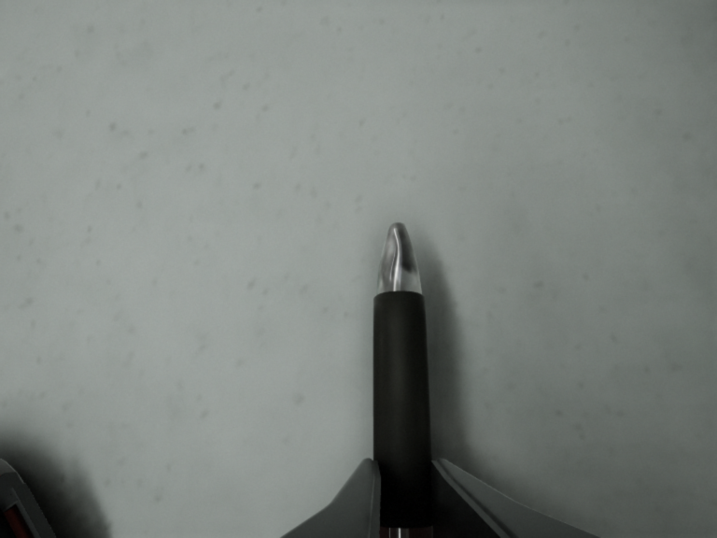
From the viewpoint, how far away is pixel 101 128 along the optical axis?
0.531 ft

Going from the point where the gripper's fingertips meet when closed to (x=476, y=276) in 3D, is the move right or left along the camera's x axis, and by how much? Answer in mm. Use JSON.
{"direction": "right", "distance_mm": 21}

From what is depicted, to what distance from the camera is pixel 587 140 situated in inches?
5.92

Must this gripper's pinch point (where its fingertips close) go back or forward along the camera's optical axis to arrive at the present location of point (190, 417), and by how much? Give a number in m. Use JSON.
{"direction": "forward", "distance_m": 0.025}

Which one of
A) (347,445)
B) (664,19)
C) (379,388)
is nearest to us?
(379,388)

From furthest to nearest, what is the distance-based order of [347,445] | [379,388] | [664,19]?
[664,19] → [347,445] → [379,388]

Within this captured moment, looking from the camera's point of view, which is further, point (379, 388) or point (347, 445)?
point (347, 445)

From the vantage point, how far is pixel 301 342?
142mm

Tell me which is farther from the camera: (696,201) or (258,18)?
(258,18)

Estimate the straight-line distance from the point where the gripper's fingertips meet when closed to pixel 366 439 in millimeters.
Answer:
22

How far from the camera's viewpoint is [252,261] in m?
0.149

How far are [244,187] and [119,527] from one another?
0.284ft

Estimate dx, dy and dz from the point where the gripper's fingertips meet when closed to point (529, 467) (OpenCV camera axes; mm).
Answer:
(30, 4, 17)

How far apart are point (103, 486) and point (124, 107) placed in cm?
9.9

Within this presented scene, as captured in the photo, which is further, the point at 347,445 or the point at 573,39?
the point at 573,39

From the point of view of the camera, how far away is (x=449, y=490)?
0.089m

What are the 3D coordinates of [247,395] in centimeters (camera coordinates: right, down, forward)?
(-2.6, 3.0, 14.0)

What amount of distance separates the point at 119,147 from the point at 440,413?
0.361ft

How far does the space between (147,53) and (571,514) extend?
0.162m

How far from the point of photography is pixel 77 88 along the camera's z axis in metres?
0.166

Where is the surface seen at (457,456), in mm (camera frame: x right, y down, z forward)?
(23, 42, 133)

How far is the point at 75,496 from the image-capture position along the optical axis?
0.449ft

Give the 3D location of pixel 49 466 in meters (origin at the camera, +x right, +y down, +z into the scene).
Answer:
(-0.073, 0.047, 0.139)

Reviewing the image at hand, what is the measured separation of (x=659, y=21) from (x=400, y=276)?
0.351ft

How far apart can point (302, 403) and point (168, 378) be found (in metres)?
0.033

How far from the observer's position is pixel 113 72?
16.6 cm

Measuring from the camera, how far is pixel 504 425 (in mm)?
134
